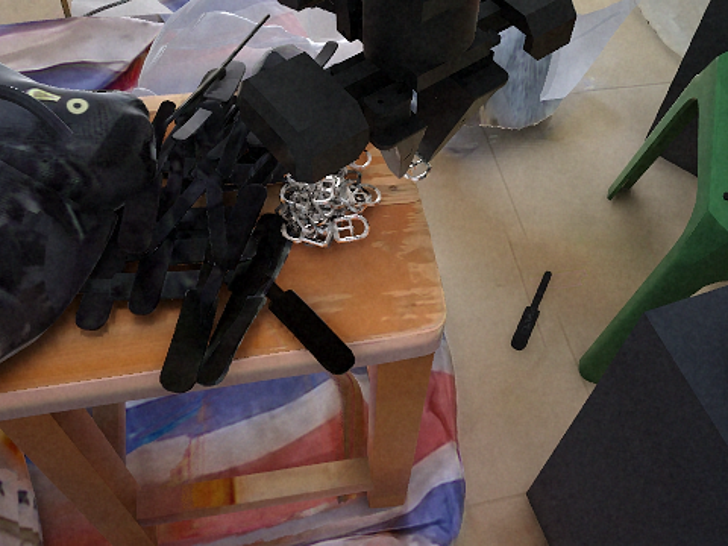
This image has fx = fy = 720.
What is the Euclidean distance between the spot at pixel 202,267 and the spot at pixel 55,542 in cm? 44.9
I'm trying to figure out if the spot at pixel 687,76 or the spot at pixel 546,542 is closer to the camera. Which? spot at pixel 546,542
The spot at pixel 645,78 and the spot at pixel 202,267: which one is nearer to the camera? spot at pixel 202,267
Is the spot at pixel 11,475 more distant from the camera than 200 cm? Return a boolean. false
